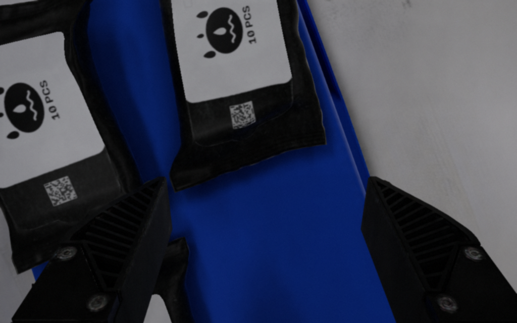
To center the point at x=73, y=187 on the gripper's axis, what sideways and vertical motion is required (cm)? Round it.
Aligning the claw with the point at x=73, y=187 in the end effector's frame takes 9 cm left and 1 cm down.

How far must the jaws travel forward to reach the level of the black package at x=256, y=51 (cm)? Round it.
Along where the gripper points, the separation between its tips and the black package at x=256, y=51 is 5 cm.

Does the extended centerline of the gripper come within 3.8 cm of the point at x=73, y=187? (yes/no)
no

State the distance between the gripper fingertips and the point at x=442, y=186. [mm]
Measured from the fingertips, the point at x=442, y=186 is 197 mm away.

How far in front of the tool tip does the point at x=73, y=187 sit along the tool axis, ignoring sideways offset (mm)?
Along the tool axis, the point at x=73, y=187 sits beyond the tool tip by 15 mm.

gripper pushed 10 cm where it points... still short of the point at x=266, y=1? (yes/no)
no

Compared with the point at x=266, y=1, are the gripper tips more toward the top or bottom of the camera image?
The gripper tips are closer to the bottom edge than the point at x=266, y=1.

